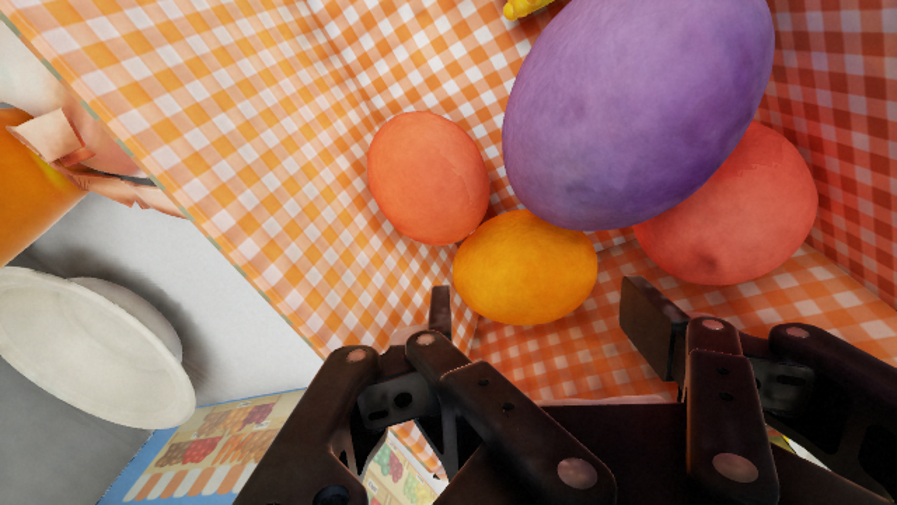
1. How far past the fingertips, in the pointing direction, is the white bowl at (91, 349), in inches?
5.7
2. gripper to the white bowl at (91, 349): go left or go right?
left
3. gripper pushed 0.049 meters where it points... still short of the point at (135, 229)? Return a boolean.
True
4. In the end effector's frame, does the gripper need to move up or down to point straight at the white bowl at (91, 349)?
down
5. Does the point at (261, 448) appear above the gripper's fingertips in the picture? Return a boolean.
False
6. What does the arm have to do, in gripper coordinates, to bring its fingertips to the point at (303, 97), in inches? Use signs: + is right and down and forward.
(-3.4, -2.9, 0.5)
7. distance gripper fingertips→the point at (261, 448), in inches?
9.3
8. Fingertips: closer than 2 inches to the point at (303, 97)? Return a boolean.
False
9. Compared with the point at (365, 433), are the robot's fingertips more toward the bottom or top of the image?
Top
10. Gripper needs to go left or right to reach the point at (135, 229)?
left
